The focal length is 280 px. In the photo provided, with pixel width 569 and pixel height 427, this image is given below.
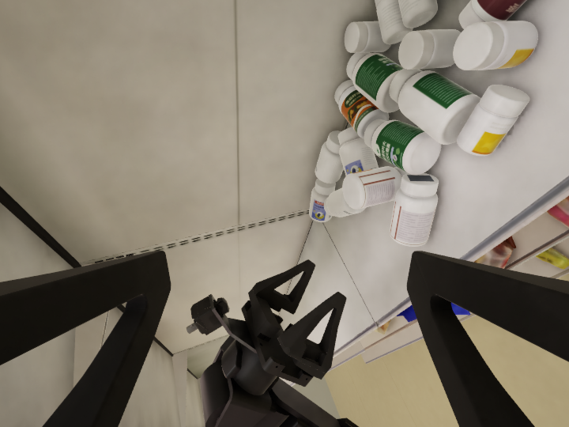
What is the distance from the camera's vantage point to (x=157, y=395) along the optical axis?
882 mm

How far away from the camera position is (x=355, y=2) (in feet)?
1.074

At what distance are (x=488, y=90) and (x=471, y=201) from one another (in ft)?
0.382

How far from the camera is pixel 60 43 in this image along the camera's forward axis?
26.5 centimetres

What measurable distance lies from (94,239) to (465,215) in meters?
0.559

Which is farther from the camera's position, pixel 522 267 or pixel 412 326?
pixel 412 326

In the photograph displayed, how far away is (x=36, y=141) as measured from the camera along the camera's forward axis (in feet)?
1.078

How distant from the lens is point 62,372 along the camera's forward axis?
41.2 cm

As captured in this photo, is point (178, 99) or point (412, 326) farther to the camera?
point (412, 326)

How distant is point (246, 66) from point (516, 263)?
0.674 meters

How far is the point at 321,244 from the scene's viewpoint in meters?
0.704

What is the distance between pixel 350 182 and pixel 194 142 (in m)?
0.226

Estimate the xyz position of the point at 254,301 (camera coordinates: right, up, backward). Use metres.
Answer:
(-0.036, -0.107, -0.348)

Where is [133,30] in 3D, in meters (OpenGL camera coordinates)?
(-0.146, 0.177, -0.276)

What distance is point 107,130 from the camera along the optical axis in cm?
34.6

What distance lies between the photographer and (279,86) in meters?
0.381

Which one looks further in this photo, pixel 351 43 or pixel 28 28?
pixel 351 43
